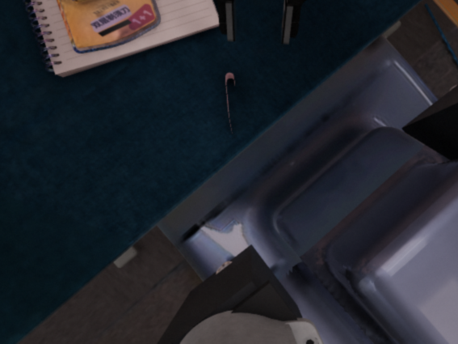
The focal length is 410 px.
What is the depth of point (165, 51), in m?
0.441
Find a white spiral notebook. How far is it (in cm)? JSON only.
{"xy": [197, 10], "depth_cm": 43.6}
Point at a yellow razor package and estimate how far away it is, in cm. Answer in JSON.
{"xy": [117, 16], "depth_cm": 42.5}
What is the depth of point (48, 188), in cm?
42.8
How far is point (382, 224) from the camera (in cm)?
46.5
